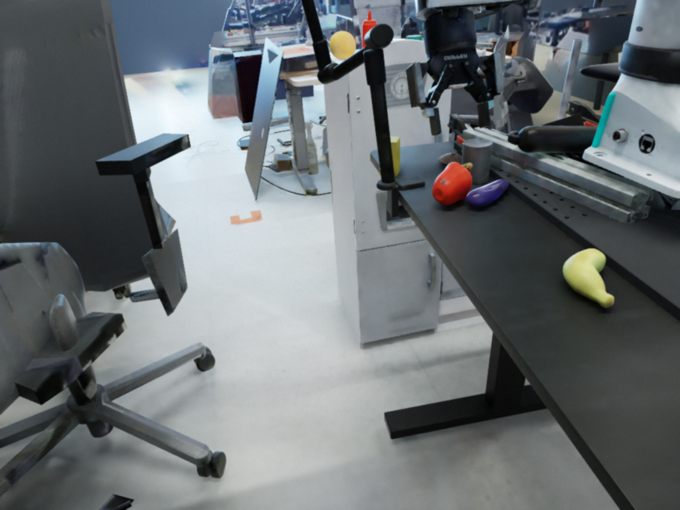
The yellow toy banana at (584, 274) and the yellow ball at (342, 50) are ninety-one centimetres apart.
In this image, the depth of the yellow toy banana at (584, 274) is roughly forty-nine centimetres.
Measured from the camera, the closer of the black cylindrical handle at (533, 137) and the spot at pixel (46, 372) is the black cylindrical handle at (533, 137).
